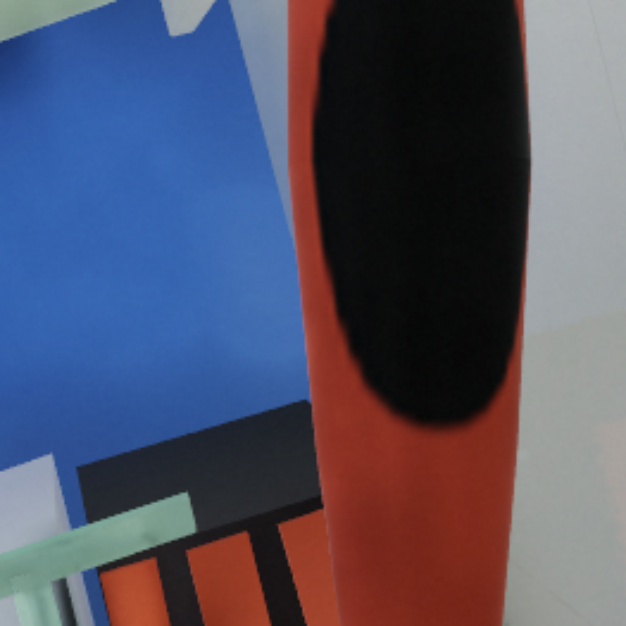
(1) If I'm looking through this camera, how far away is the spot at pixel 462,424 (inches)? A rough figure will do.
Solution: Looks like 4 inches.
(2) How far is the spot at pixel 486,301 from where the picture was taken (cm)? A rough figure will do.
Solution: About 9 centimeters from the camera.
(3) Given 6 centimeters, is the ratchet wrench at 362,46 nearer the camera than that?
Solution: no
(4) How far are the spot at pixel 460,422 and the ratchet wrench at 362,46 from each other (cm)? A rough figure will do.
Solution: Somewhere around 2 centimeters.
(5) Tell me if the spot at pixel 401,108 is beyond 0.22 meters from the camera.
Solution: no
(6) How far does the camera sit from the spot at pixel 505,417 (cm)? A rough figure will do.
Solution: 9 centimeters from the camera.
